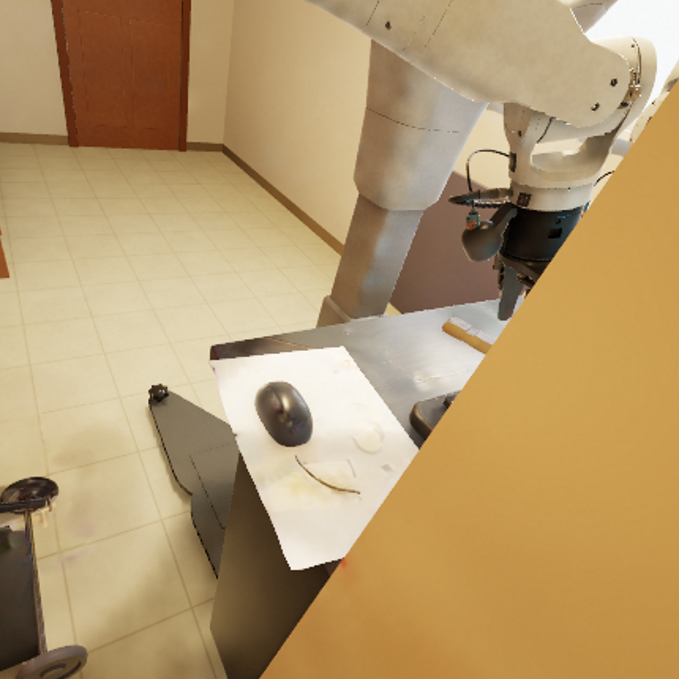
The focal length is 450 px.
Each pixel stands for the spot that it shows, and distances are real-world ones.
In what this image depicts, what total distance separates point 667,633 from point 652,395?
0.307ft

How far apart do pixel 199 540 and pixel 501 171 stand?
173.4cm

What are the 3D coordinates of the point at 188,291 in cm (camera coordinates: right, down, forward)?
(-73.0, -22.1, 208.3)

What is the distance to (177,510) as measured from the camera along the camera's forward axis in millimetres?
1170

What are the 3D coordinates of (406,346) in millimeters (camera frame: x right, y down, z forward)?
(101, 16, 731)

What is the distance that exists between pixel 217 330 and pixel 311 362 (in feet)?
4.44

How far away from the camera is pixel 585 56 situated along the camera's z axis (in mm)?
393

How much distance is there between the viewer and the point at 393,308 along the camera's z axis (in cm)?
243.1

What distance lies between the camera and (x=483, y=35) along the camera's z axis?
0.38 meters

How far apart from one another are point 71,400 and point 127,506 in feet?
1.53

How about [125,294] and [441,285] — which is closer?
[125,294]

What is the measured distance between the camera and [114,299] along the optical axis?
6.187 feet

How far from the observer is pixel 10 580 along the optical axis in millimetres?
844

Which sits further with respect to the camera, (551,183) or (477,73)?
(551,183)

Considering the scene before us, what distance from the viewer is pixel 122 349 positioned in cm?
163.9

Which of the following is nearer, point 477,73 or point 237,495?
point 477,73

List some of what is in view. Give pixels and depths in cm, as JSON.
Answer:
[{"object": "black computer mouse", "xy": [294, 423], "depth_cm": 49.2}]

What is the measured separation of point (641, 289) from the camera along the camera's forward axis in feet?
0.58
